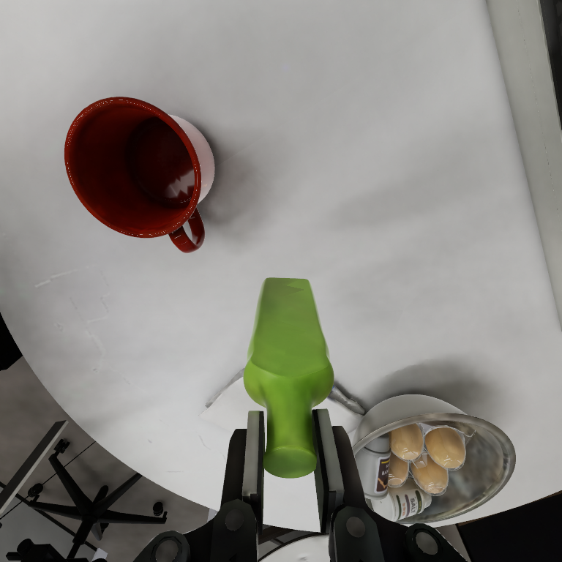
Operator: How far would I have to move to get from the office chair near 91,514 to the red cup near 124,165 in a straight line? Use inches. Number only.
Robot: 75.1
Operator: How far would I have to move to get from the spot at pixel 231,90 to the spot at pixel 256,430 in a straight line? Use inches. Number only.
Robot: 10.3
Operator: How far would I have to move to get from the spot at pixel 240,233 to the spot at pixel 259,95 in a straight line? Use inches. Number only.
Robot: 4.8
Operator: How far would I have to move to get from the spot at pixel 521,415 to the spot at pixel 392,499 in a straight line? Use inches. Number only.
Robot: 8.6
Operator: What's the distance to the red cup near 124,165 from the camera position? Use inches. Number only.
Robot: 10.8
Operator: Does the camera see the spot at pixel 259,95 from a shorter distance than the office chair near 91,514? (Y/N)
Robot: Y
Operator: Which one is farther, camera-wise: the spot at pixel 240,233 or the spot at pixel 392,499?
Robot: spot at pixel 392,499
